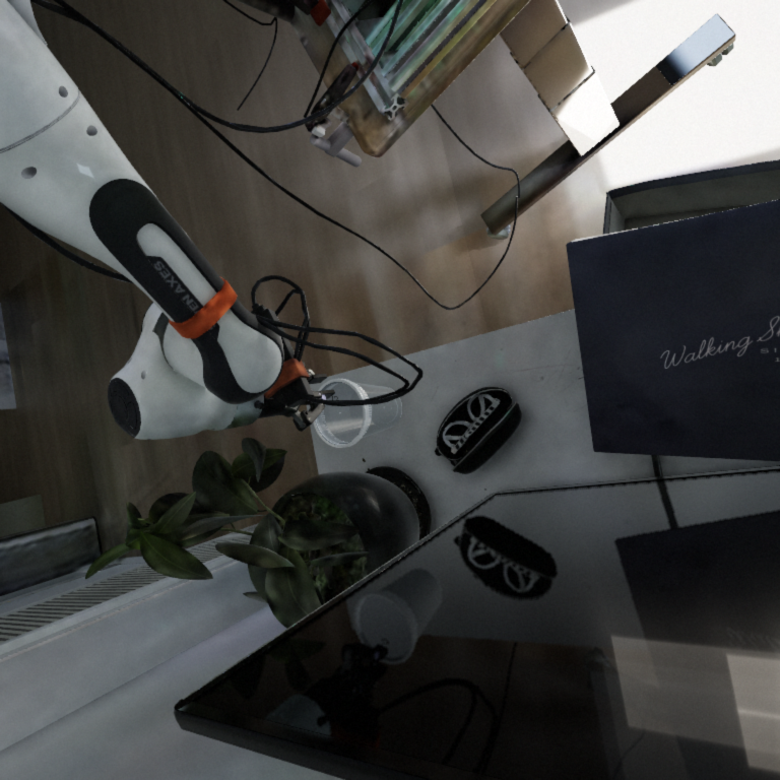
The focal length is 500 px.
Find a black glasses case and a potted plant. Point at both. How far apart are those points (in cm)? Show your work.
Black glasses case: pixel (489, 442), depth ≈ 77.0 cm
Potted plant: pixel (294, 543), depth ≈ 64.5 cm
Gap in the image plane ≈ 30.2 cm
Depth gap = 77.0 - 64.5 = 12.5 cm
Distance = sqrt(gap in the image plane^2 + depth gap^2) = sqrt(30.2^2 + 12.5^2) = 32.7 cm
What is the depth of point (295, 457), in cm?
194.2
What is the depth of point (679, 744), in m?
0.21
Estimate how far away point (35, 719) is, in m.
0.88
